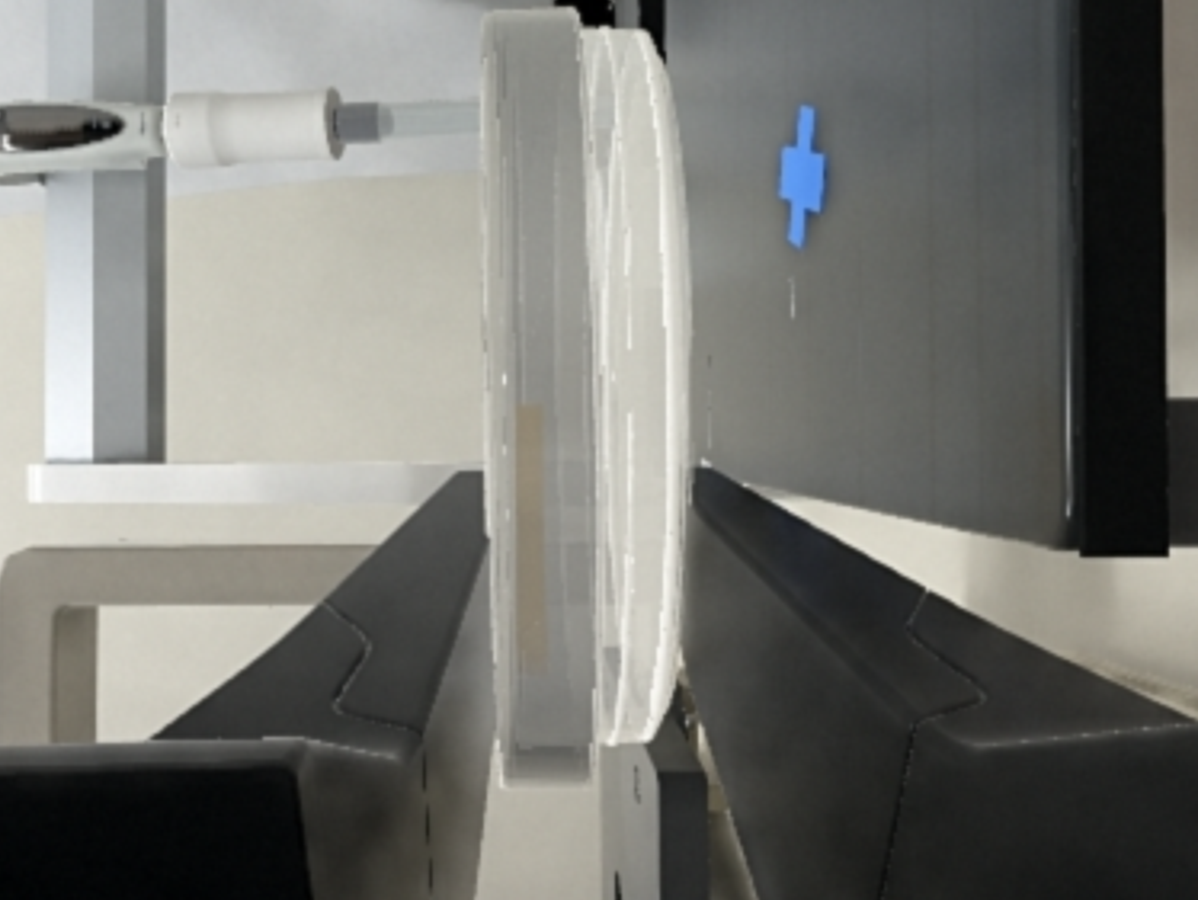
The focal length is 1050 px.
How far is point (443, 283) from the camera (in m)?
0.93
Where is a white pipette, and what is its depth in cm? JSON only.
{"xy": [209, 120], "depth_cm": 38.7}
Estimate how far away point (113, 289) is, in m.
0.45
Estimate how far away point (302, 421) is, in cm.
92.0
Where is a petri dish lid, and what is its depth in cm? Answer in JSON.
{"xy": [562, 498], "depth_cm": 8.7}
